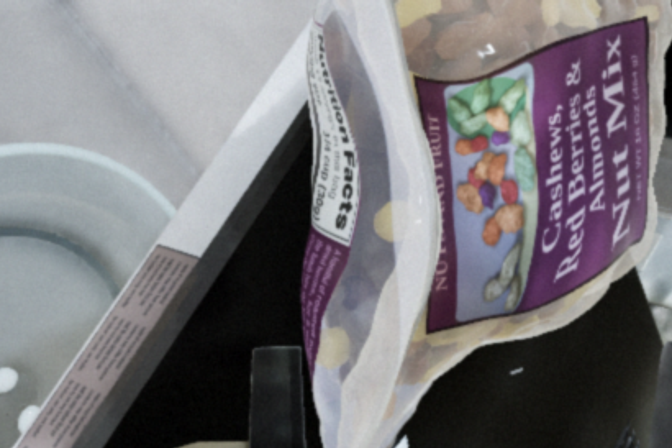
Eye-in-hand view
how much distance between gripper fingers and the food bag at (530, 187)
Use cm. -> 11.9
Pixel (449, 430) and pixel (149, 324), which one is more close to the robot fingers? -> pixel (149, 324)
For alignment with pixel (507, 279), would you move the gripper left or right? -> right
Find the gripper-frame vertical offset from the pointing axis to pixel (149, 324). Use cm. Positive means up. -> -3.0
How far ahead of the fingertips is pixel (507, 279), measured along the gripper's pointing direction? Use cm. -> 11.2
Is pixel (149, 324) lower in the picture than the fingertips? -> no
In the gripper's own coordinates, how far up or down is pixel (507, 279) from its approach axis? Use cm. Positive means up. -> -2.0
